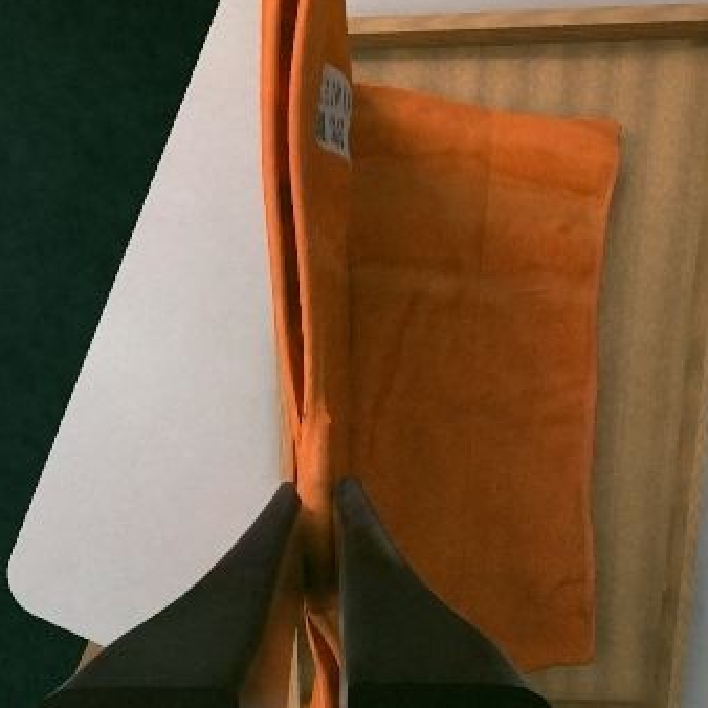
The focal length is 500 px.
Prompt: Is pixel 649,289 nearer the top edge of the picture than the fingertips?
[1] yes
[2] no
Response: 1

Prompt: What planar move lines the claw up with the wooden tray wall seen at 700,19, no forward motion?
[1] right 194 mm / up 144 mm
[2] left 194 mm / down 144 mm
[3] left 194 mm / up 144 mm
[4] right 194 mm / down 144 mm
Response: 1

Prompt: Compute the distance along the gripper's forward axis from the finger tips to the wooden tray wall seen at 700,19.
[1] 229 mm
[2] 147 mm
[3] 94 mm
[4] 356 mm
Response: 1

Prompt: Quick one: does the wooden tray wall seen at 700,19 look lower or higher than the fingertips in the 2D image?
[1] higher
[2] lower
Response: 1

